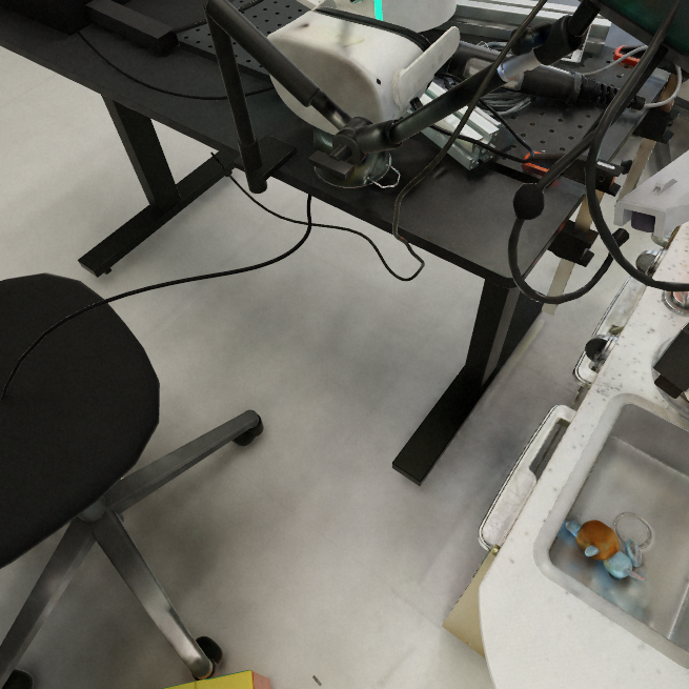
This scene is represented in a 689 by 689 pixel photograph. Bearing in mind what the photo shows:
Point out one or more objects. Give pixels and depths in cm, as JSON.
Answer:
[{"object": "toy", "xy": [601, 544], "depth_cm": 62.3}]

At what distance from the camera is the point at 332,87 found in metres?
0.574

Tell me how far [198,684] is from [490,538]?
520 mm

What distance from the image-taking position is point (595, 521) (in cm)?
64.3

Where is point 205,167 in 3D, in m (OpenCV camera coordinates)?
(-0.419, -0.534, 1.720)

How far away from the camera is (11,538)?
70.5 centimetres

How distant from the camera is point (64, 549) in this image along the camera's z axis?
3.401 ft

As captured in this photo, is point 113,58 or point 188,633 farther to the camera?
point 188,633

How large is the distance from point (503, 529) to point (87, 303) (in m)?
0.704

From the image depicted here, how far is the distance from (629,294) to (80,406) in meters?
0.863

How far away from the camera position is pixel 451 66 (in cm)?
69.9

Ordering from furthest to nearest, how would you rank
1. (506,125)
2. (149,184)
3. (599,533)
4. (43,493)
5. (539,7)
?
1. (149,184)
2. (43,493)
3. (506,125)
4. (599,533)
5. (539,7)

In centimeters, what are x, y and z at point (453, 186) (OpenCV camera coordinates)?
(12.8, -18.4, 66.3)

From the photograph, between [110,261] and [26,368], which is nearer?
[26,368]

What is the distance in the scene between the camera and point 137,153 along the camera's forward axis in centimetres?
145.0

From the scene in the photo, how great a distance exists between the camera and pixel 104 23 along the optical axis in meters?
0.897

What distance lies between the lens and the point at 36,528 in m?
0.716

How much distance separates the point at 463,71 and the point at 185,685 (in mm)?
964
